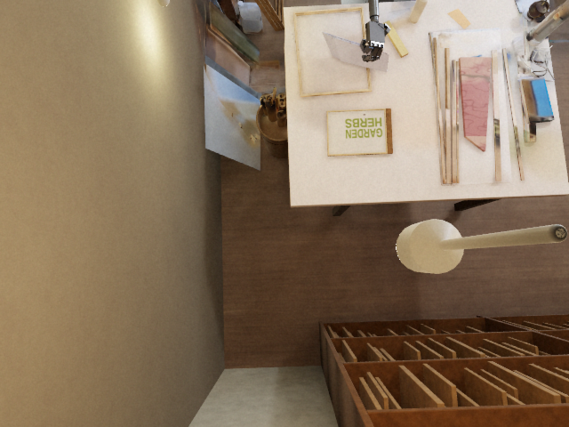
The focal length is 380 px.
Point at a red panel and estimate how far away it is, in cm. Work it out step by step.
Position in the image: (471, 86)
Edge pixels: (475, 56), (475, 145)
Span in pixels = 145 - 56 = 89 px
True span: about 51.6 cm
Depth = focal length * true span / span in pixels = 380 * 51.6 / 89 = 220.3 cm
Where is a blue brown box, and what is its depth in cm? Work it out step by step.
Position in the image: (530, 86)
Edge pixels: (531, 78), (541, 122)
Span in pixels = sqrt((541 - 531)^2 + (122 - 78)^2) = 45 px
True span: about 26.1 cm
Depth = focal length * true span / span in pixels = 380 * 26.1 / 45 = 220.4 cm
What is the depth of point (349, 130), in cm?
212.2
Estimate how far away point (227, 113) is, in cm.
275.2
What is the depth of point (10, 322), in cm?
72.6
